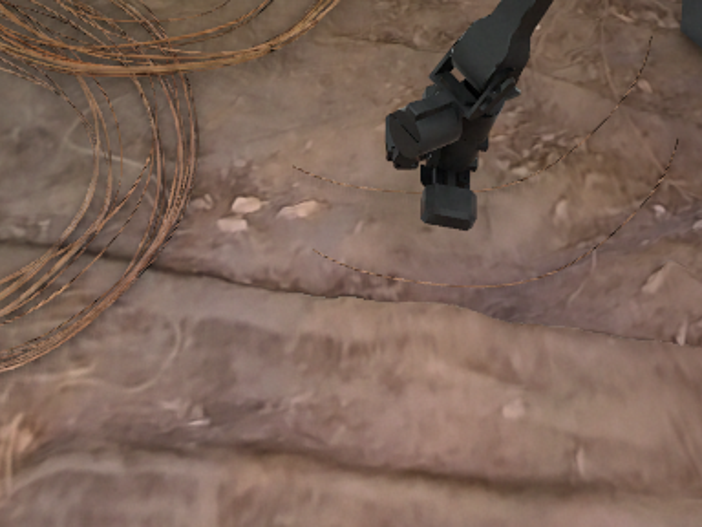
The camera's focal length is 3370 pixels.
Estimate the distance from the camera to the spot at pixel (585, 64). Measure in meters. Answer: 4.09 meters
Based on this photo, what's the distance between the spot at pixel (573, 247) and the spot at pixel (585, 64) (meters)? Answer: 0.26 meters
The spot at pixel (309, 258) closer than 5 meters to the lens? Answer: yes
